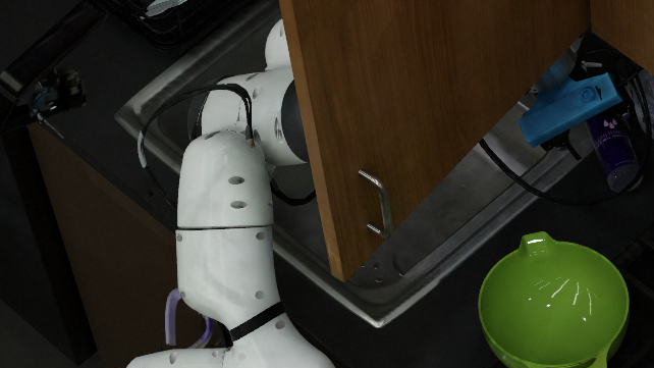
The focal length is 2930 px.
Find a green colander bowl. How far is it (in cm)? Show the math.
Location: (582, 319)
Edge pixels: (494, 266), (614, 355)
Size in pixels = sqrt((614 - 494)^2 + (355 - 266)^2) = 149 px
Actual size: about 19.5 cm
Distance from the camera = focal length * actual size / size in pixels = 2930 * 19.5 / 149 = 383.5 cm
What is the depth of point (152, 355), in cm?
336.5
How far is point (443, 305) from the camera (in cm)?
385.4
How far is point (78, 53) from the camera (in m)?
4.176
